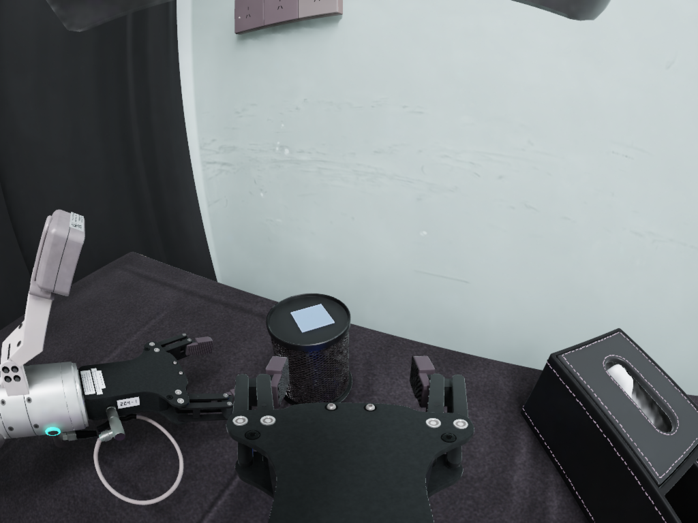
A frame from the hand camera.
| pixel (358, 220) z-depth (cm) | 69.9 |
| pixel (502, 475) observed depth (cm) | 24.9 |
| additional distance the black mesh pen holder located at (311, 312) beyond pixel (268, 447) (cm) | 24.1 |
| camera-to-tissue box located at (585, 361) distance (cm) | 25.3 |
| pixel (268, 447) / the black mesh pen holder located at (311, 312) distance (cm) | 24.2 |
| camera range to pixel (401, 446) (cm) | 9.5 |
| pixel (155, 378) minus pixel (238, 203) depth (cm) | -60.5 |
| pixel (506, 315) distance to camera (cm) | 63.5 |
